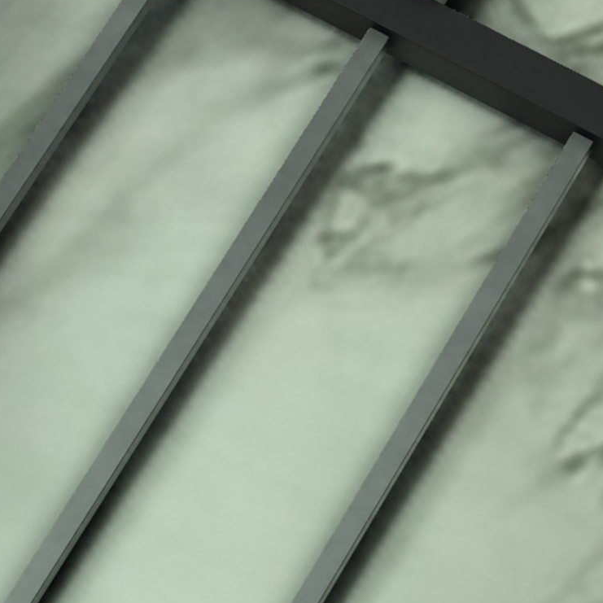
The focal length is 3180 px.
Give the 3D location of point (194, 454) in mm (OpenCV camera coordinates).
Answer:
(-27, 38, 793)

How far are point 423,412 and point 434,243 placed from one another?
53mm

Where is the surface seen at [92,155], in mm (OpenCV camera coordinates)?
(-54, -38, 827)

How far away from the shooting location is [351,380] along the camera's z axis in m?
0.803

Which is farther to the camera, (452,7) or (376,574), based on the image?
(452,7)

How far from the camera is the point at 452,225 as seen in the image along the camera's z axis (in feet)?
2.696

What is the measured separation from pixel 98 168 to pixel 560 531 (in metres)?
0.153

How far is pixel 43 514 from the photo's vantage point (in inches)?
30.92

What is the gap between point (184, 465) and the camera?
79.2 centimetres

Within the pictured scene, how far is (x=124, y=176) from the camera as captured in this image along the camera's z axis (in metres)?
0.825

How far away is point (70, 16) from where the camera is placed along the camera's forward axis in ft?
2.768

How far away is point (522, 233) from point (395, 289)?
1.40 inches

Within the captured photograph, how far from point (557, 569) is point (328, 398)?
0.236ft

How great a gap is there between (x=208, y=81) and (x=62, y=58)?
0.129ft

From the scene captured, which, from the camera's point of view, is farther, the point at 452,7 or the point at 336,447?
the point at 452,7

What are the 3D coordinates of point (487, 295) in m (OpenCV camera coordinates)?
(0.047, -0.001, 0.800)

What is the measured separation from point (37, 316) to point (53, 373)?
0.016m

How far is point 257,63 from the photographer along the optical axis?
0.840m

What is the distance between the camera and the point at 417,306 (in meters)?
0.812

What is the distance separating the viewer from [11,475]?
78.9 centimetres

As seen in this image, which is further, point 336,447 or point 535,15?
point 535,15
